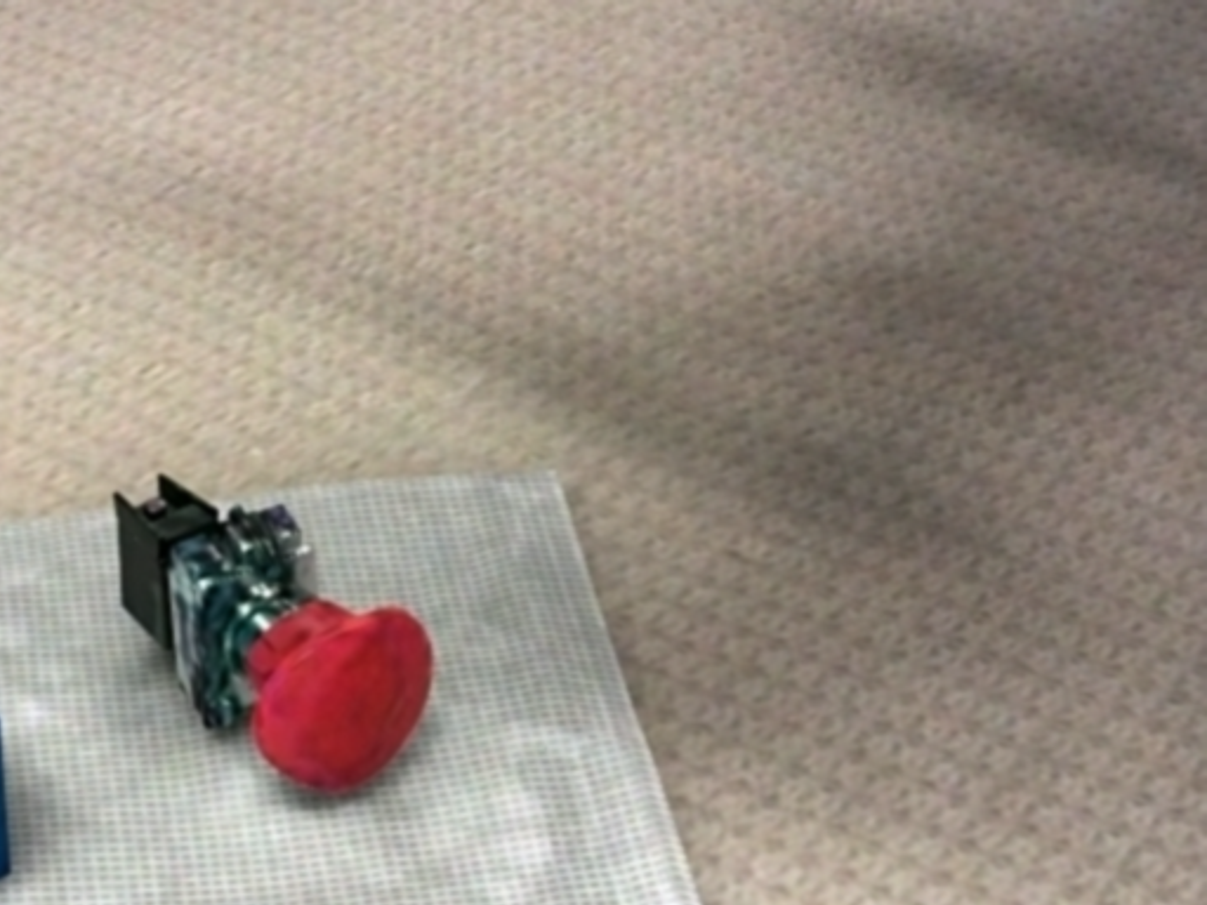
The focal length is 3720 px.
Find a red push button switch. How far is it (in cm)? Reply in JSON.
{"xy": [248, 571], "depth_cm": 73.2}
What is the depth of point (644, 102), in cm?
97.0
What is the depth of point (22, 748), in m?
0.745
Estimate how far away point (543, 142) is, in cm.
95.3
